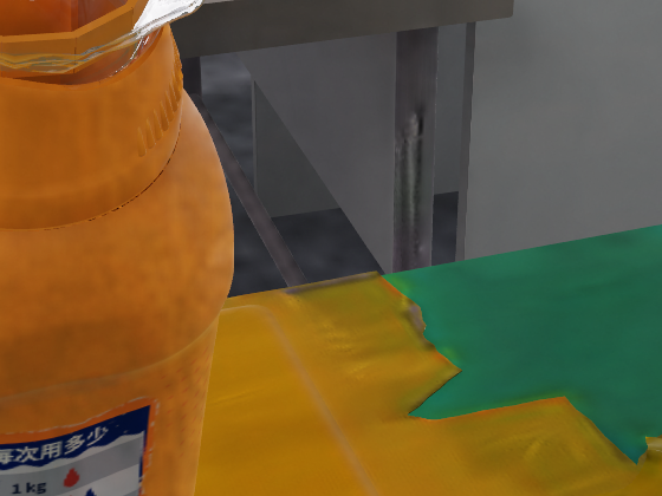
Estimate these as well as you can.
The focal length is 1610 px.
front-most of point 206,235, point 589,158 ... point 206,235
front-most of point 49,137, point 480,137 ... point 49,137
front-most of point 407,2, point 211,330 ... point 211,330
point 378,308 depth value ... 95.3 cm
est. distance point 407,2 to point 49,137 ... 117.7 cm
